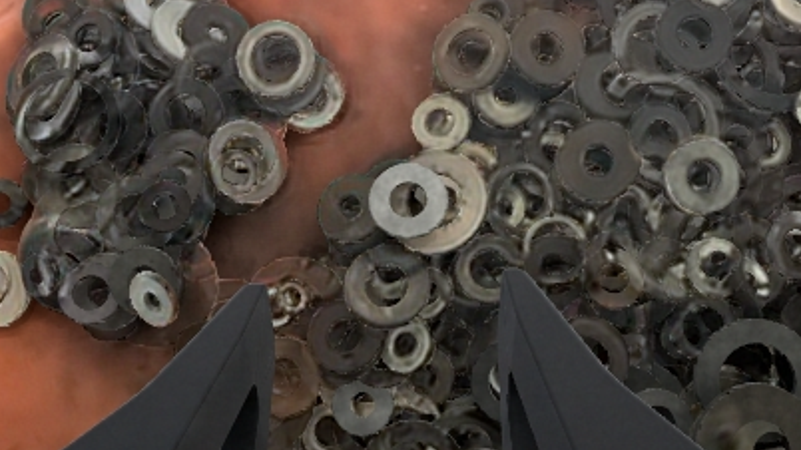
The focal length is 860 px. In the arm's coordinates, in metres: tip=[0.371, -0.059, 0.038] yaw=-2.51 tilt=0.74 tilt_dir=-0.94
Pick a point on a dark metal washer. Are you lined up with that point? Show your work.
Dark metal washer: at (100, 158)
Going straight down, the gripper lands at: (393, 299)
Gap right in the picture ≈ -0.061 m
Gap up in the picture ≈ 0.030 m
Picture right, in the arm's axes = (cos(yaw), sin(yaw)) = (cos(-2.51), sin(-2.51)) = (-0.807, -0.590)
Picture up, in the arm's axes = (-sin(yaw), cos(yaw)) = (0.590, -0.807)
Move = gap right × picture right + gap up × picture up = -0.061 × (-0.807, -0.590) + 0.030 × (0.590, -0.807) = (0.067, 0.012) m
Target = tip + move = (0.371, -0.059) + (0.067, 0.012) = (0.438, -0.047) m
Distance to move = √(0.067² + 0.012²) = 0.068 m
Lined up (within 0.02 m)? 0.068 ≥ 0.02, so no
